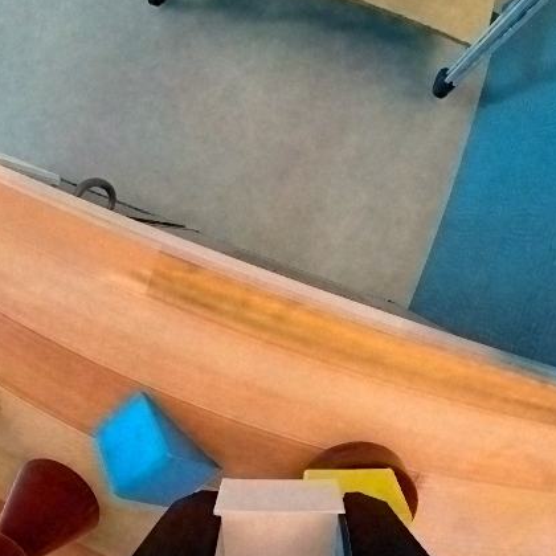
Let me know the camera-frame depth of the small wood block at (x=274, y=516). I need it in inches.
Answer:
3.3 inches
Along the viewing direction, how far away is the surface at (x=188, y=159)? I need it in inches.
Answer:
26.3 inches
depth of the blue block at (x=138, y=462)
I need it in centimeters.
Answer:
13.1 centimeters
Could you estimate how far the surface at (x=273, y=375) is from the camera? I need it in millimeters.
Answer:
144 millimeters
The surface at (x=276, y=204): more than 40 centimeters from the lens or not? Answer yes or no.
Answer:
yes
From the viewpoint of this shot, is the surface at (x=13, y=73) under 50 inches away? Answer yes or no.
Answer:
yes
